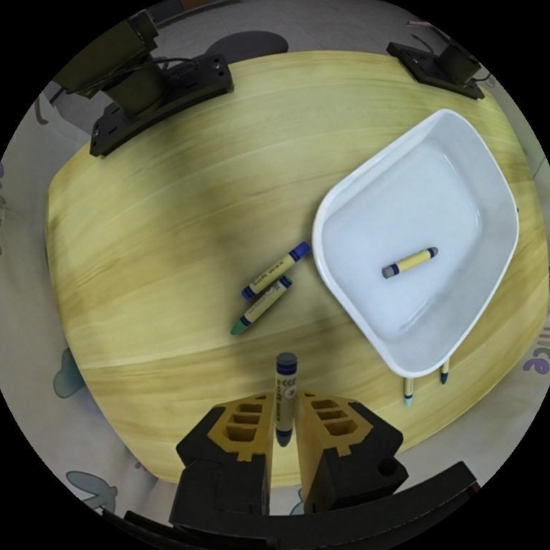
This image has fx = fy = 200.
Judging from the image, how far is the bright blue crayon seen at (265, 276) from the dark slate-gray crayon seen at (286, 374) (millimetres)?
93 millimetres
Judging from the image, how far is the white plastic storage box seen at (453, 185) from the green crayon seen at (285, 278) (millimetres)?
231 millimetres
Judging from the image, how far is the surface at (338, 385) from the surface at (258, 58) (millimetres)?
406 millimetres
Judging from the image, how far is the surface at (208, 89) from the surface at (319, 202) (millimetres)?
174 millimetres
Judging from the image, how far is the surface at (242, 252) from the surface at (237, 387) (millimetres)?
136 millimetres
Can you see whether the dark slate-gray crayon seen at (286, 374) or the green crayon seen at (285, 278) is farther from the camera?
The green crayon
